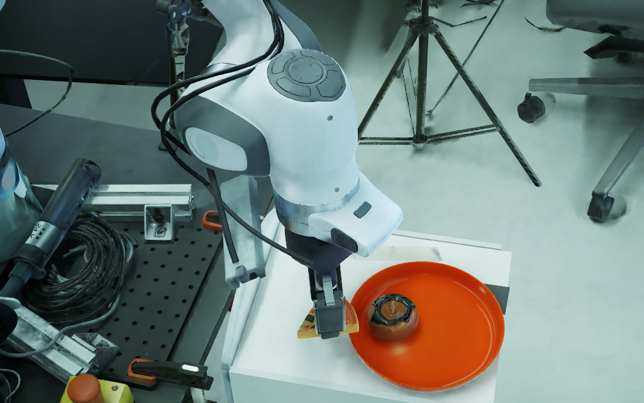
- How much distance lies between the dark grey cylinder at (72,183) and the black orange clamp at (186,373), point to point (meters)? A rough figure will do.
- 0.3 meters
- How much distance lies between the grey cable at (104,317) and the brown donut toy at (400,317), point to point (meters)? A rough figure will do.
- 0.4 meters
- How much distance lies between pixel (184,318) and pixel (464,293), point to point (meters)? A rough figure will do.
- 0.4 meters
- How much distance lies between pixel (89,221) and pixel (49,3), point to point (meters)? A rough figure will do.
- 0.6 meters
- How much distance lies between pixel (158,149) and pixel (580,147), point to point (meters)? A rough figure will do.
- 1.4 meters
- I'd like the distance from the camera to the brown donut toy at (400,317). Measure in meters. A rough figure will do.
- 1.2 meters
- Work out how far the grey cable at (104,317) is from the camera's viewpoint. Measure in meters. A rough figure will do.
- 1.3 meters
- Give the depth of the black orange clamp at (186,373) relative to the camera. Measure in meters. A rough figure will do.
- 1.2 meters
